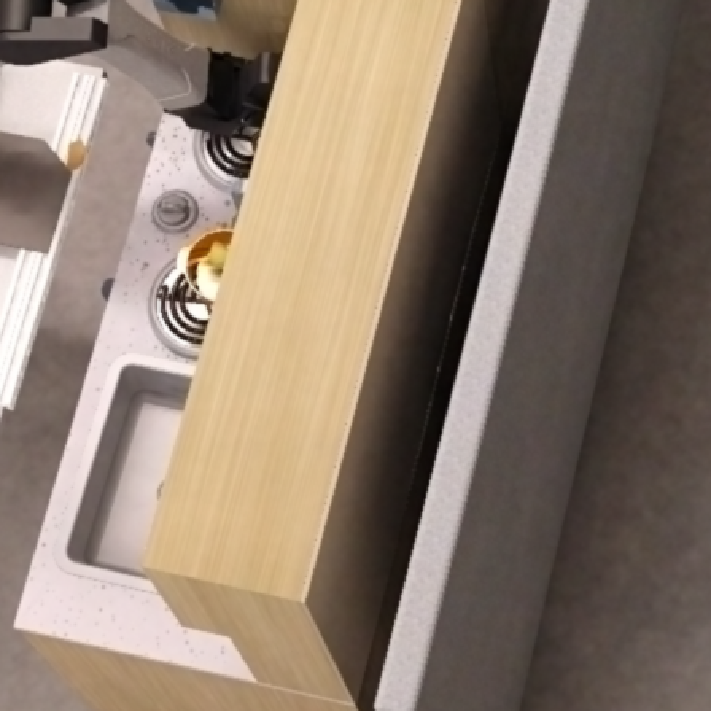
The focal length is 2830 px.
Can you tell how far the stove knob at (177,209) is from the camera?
3.22 m.
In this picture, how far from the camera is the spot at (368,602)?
2.98 m.
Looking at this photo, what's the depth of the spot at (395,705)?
2.60 m.
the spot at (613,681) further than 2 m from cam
Yes.
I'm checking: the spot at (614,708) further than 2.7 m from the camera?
Yes.
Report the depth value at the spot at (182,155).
3.26 m.
